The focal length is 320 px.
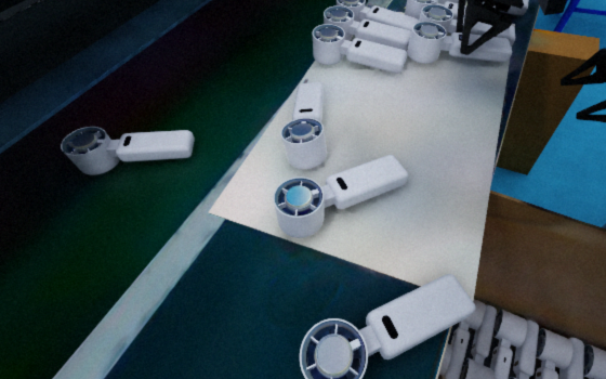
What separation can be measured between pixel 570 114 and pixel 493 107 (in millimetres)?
1221

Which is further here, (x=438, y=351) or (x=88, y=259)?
(x=88, y=259)

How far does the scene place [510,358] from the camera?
567 millimetres

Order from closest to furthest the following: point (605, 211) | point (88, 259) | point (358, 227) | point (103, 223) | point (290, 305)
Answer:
1. point (290, 305)
2. point (358, 227)
3. point (88, 259)
4. point (103, 223)
5. point (605, 211)

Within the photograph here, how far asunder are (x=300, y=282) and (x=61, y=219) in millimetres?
353

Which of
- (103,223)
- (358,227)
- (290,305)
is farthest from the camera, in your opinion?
(103,223)

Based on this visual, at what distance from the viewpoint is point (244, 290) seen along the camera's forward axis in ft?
1.22

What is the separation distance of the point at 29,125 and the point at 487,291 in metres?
0.91

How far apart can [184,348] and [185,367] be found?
18 mm

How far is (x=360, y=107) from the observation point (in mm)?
502

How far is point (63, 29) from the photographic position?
84.6 cm

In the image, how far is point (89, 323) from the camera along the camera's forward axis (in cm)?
39.0

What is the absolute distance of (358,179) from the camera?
383 millimetres

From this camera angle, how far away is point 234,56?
657mm

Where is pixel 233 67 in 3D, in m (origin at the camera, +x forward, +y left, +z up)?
(0.635, 0.128, 0.237)

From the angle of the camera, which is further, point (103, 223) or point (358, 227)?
point (103, 223)

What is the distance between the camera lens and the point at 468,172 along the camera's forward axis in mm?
397

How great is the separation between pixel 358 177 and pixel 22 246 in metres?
0.45

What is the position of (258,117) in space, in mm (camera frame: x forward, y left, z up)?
(539, 68, 120)

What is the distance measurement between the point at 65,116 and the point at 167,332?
18.80 inches

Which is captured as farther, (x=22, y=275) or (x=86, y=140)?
(x=86, y=140)

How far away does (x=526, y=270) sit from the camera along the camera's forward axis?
0.51 metres

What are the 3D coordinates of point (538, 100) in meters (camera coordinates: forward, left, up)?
(0.904, -0.733, 0.277)
